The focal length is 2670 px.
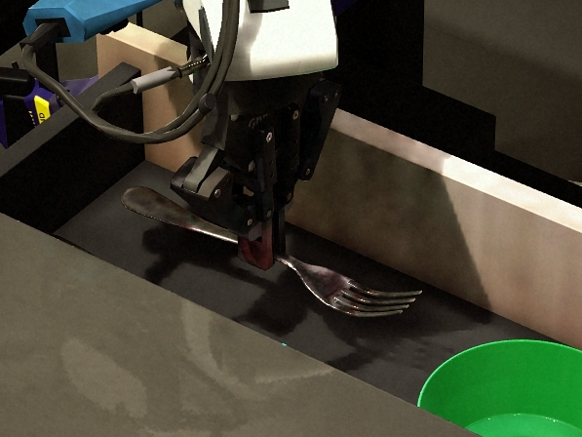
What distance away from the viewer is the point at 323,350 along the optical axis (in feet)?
5.024

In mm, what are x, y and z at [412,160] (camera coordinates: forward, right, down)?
(1534, 70, -33)

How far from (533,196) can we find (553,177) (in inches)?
50.23

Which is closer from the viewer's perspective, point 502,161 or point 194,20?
point 194,20

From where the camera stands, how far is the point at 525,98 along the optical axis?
3068mm

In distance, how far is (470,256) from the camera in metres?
1.545

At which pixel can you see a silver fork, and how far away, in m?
(315, 277), 1.519 m

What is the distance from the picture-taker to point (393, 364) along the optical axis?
4.993 ft

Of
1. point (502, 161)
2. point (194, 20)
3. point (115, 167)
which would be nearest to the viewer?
point (194, 20)

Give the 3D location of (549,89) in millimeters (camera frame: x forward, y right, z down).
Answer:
(3082, 299, -149)

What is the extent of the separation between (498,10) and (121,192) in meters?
1.619

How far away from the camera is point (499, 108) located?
10.013ft

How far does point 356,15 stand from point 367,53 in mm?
44

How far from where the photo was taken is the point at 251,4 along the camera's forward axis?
136.0 centimetres

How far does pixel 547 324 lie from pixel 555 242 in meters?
0.061

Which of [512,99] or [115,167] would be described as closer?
[115,167]

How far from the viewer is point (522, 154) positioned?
2.983 meters

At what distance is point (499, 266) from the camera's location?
1.535m
